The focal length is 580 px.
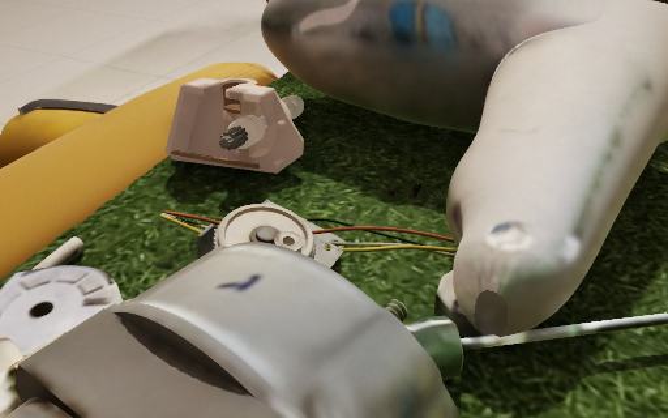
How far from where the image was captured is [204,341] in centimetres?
9.5

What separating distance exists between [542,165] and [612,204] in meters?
0.028

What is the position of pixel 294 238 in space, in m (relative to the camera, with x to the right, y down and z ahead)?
(-0.014, 0.010, 0.202)

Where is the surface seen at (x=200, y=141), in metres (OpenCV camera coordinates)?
(-0.071, -0.036, 0.310)

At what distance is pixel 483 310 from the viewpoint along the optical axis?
18.7 centimetres

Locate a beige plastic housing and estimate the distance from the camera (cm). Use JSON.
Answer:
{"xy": [234, 122], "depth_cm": 28.8}

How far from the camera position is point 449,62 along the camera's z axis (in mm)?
273

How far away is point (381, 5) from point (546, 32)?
2.98 inches

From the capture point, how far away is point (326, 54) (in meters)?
0.305

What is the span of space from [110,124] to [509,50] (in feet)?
1.141

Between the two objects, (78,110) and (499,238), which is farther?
(78,110)

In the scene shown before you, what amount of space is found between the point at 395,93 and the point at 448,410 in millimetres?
213

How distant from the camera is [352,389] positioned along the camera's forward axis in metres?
0.095

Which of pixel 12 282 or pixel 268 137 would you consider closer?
pixel 12 282

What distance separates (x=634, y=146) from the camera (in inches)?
8.45

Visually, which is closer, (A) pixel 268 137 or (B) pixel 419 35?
(B) pixel 419 35

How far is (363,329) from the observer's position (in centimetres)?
10.3

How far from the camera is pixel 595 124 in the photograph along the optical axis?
21.4cm

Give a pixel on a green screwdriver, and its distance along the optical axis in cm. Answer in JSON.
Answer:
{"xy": [442, 338], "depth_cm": 17.9}
